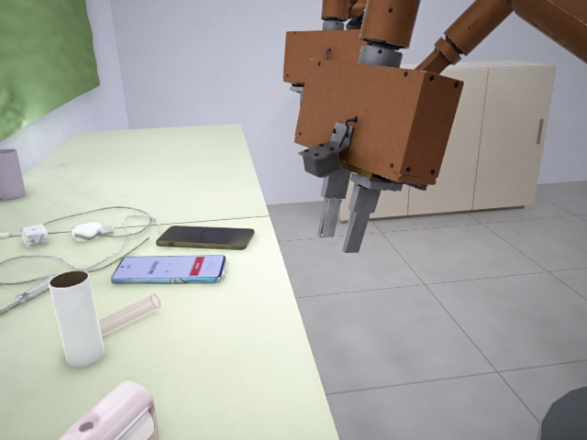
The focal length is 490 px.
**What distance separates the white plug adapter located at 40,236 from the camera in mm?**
863 millimeters

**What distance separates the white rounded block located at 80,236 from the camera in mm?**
869 millimeters

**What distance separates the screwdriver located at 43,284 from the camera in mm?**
708 millimeters

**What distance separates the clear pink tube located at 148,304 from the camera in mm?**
637 millimeters

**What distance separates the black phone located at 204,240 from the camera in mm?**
845 millimeters

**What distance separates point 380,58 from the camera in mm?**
406 millimeters

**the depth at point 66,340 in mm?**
539 millimeters

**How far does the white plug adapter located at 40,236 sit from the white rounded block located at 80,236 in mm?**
67 millimeters

